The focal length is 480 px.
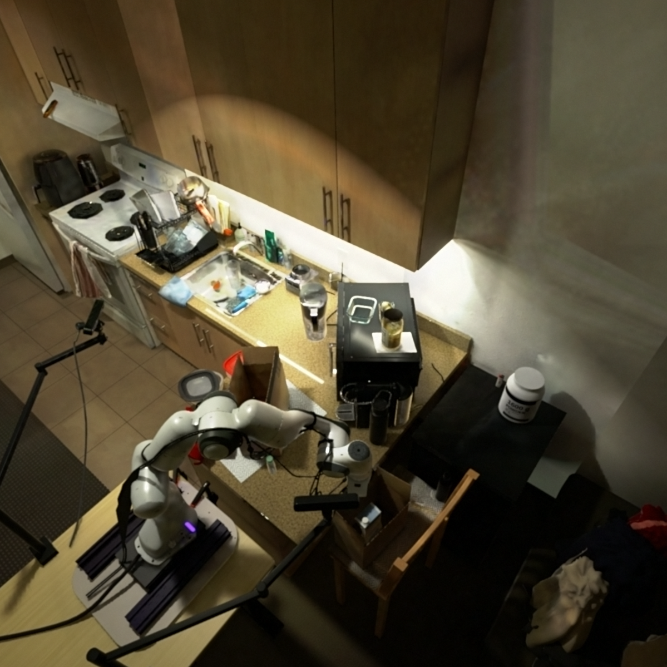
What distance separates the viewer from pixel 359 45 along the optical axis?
1.480 meters

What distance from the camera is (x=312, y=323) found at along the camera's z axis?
7.392ft

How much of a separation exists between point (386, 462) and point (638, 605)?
1.450 metres

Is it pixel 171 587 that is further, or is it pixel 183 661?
pixel 171 587

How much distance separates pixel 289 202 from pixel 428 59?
36.58 inches

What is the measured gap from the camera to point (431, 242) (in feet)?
6.170

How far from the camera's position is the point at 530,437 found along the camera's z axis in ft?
6.730

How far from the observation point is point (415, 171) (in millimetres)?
1615

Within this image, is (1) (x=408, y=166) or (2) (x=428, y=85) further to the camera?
(1) (x=408, y=166)

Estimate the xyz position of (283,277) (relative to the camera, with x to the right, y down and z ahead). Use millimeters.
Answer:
(-295, -331, 2834)

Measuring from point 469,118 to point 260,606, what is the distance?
2.277 m

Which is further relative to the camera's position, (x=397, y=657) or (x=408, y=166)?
(x=397, y=657)

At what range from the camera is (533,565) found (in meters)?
2.045

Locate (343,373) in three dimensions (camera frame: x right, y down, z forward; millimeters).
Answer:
(43, 171, 2024)

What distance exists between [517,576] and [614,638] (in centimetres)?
39.9

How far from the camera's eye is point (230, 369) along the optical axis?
227.5 cm

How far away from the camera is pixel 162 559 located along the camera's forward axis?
1636mm
